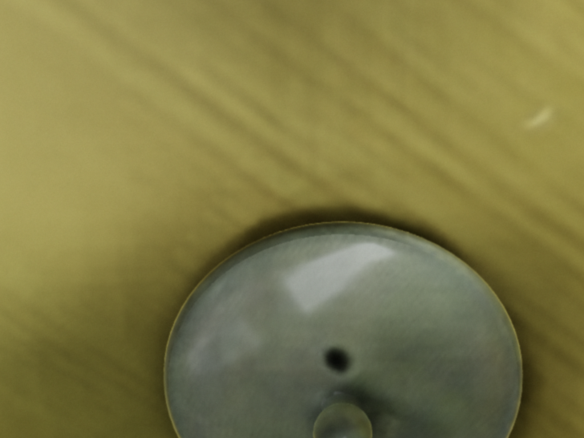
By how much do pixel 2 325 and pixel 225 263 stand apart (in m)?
0.045

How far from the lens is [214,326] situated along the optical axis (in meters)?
0.138

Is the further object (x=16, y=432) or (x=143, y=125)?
(x=16, y=432)

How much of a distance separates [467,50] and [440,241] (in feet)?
0.099

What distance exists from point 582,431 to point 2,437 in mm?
101

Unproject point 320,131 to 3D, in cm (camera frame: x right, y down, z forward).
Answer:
(0.4, -1.3, 14.0)

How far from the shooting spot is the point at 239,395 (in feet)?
0.462

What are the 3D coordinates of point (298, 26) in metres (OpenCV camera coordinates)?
(0.001, -0.027, 0.134)

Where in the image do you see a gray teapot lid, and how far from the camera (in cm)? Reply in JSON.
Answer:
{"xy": [404, 318], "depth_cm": 13.4}

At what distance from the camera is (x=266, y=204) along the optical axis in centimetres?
14.5

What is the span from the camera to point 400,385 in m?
0.138

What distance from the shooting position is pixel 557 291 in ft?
0.490

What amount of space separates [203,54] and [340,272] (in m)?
0.037

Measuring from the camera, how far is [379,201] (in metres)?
0.144

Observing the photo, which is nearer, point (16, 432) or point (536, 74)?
point (536, 74)

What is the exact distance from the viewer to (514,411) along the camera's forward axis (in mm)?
143

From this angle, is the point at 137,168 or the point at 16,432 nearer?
the point at 137,168

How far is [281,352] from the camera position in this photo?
13.7 cm
